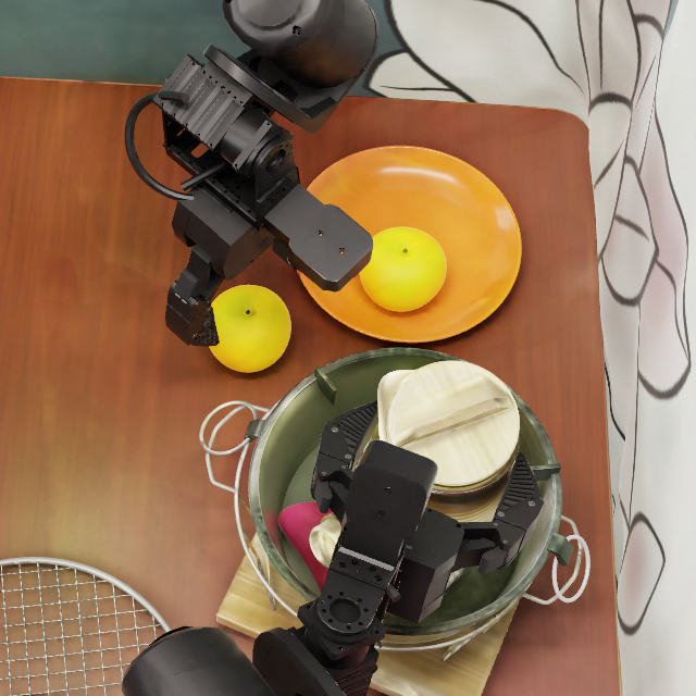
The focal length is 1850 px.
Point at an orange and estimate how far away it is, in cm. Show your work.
Location: (248, 349)
Edge pixels: (248, 372), (252, 285)
Apparent size = sqrt((252 - 248)^2 + (372 - 285)^2) = 87 px
Actual size: about 7.4 cm
Distance from the camera = focal length * actual size / apparent size = 1850 * 7.4 / 87 = 157.4 cm
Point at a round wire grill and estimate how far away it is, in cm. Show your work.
Location: (120, 584)
Edge pixels: (85, 564), (85, 688)
Apparent size = 688 - 564 = 124 px
Actual size: about 9.9 cm
Distance from the camera = focal length * actual size / apparent size = 1850 * 9.9 / 124 = 147.7 cm
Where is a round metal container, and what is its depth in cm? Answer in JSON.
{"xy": [272, 469], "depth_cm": 138.9}
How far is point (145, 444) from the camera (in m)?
1.538
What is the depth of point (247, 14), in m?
1.232
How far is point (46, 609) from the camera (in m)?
1.466
